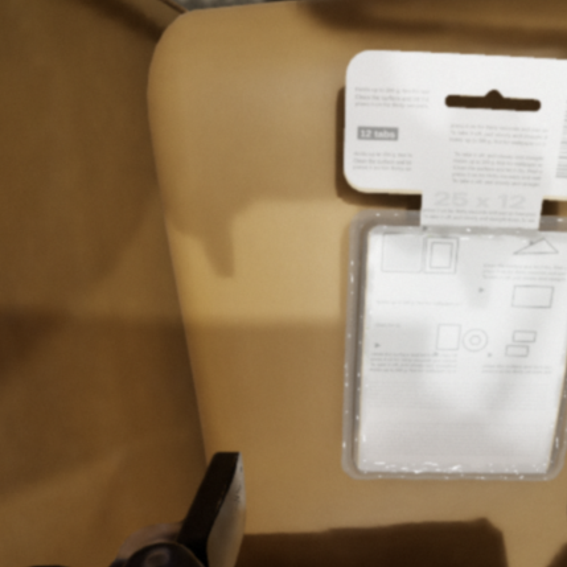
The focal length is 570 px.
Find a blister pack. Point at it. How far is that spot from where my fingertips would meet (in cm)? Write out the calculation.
Where the fingertips would meet: pixel (401, 456), depth ≈ 16.4 cm
Blister pack: pixel (469, 335), depth ≈ 22.0 cm
Ahead = object depth - fingertip depth = 22.0 - 16.4 = 5.6 cm
Right of the fingertips ≈ 3.1 cm
Down from the fingertips ≈ -3.2 cm
Total distance = sqrt(ahead^2 + right^2 + down^2) = sqrt(5.6^2 + 3.1^2 + (-3.2)^2) = 7.2 cm
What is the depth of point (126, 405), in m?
0.214
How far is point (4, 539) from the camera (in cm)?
14.6
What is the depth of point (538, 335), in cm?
22.1
